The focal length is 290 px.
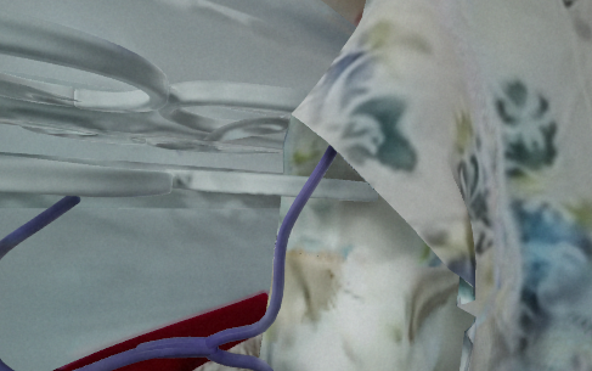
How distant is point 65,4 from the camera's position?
32.3 centimetres

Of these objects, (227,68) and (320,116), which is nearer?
(320,116)

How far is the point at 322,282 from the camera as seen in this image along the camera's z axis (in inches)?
5.70

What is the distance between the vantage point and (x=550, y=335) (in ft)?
0.33

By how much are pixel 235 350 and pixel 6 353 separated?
27.3cm

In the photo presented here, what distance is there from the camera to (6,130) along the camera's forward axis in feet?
1.02

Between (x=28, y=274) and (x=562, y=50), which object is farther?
(x=28, y=274)

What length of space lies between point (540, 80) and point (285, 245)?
0.353 ft

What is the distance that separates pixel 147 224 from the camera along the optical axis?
39.6 centimetres

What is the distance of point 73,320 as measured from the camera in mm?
377

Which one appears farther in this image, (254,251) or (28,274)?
(254,251)

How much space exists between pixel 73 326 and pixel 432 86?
0.49 meters

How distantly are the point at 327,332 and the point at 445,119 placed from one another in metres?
0.10

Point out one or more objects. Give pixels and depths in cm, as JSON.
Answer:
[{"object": "white rack", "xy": [105, 114], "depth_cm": 17.7}]

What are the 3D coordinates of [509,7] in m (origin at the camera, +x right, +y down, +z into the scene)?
(0.075, -0.063, 0.103)

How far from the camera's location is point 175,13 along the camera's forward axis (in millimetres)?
384

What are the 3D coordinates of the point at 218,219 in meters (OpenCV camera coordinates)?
(-0.120, 0.052, 0.444)

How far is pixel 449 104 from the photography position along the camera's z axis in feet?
0.30
